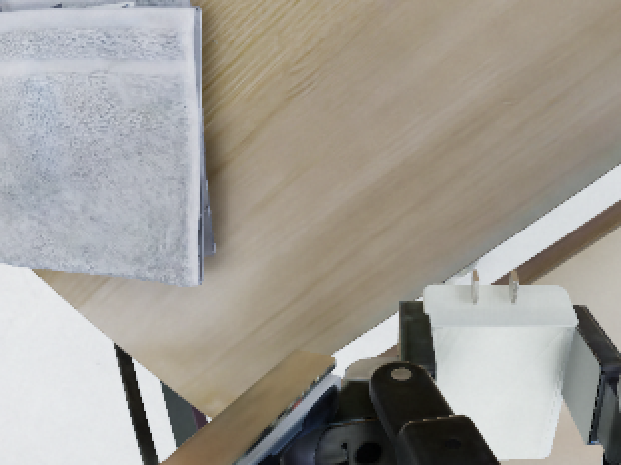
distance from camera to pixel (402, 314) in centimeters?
approximately 15.4 centimeters

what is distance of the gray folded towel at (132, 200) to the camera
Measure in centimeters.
approximately 37.6 centimeters

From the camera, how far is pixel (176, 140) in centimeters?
approximately 35.2 centimeters

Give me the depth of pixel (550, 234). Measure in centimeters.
approximately 115.6 centimeters

